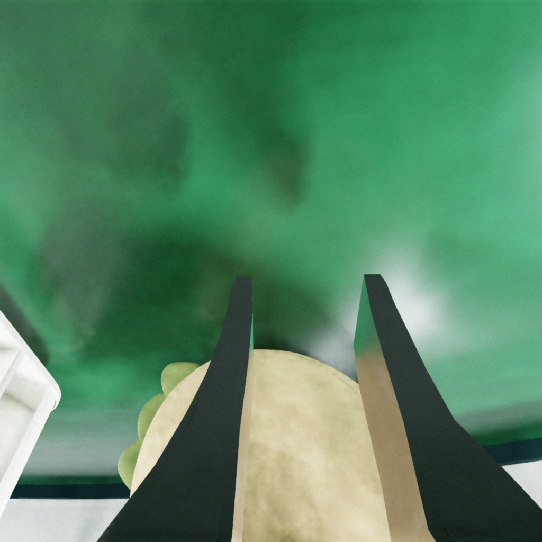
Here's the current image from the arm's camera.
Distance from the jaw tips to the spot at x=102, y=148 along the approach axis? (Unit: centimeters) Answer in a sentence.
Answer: The forward offset of the spot at x=102, y=148 from the gripper's fingertips along the tool axis is 3.5 centimeters.
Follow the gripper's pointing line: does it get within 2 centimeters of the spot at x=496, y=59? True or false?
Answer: False
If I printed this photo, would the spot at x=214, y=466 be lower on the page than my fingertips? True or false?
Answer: True.
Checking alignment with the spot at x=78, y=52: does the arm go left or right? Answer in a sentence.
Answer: In the photo, the spot at x=78, y=52 is found to the left of the gripper.
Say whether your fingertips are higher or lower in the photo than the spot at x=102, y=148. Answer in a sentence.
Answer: In the photo, the fingertips appear lower than the spot at x=102, y=148.
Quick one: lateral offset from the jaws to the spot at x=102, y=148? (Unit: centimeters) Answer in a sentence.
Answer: The TCP must translate sideways to align with the spot at x=102, y=148, by 4.5 centimeters to the left.
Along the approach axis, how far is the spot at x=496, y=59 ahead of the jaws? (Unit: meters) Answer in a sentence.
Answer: Moving straight along its axis, the tool tip reaches the level of the spot at x=496, y=59 after 0.021 meters.
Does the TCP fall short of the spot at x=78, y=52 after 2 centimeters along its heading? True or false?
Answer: True
